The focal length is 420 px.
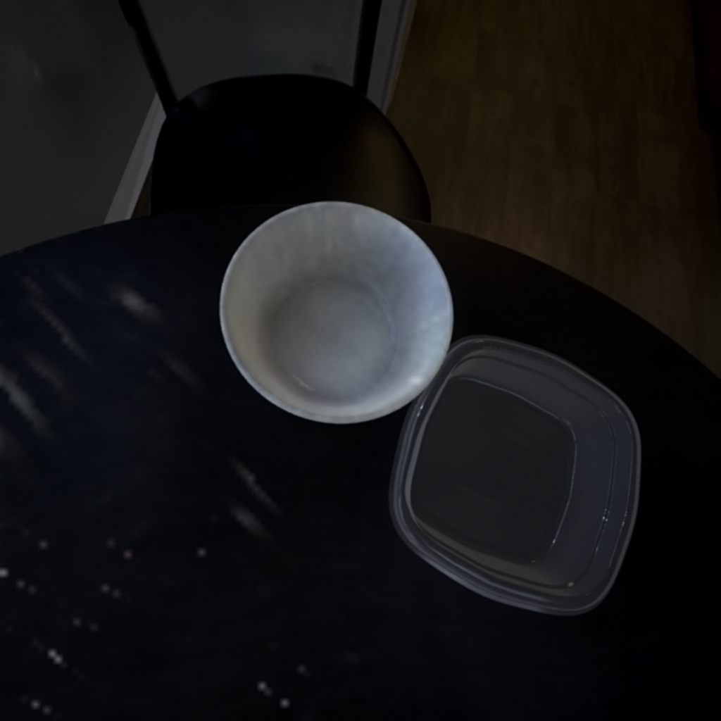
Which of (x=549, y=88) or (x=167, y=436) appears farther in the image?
(x=549, y=88)

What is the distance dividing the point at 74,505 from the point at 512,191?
4.618 ft

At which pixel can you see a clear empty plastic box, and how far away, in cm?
[510,440], 35.7 cm

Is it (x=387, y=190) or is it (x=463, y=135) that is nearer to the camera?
(x=387, y=190)

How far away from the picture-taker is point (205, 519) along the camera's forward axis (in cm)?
31.3

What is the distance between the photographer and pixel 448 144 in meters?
1.363

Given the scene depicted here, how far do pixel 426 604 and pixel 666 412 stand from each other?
10.76 inches

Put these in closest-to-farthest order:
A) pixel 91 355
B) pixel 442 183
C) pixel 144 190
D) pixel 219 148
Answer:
pixel 91 355 < pixel 219 148 < pixel 144 190 < pixel 442 183

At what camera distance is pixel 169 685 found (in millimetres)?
284

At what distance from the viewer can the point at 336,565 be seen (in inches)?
12.44

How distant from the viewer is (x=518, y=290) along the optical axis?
39.8 cm

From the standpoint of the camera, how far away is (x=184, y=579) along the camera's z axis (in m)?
0.301

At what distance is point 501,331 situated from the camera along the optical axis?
38.4 centimetres

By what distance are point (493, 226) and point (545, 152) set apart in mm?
360

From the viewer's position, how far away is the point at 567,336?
0.391m

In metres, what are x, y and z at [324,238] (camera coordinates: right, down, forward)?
(-0.028, -0.096, 0.332)

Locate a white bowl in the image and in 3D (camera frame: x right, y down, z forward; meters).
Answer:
(361, 308), at (0.001, -0.045, 0.364)

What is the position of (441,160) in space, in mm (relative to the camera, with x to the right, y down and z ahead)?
(258, -637, 1343)

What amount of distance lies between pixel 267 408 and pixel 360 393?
0.247 feet
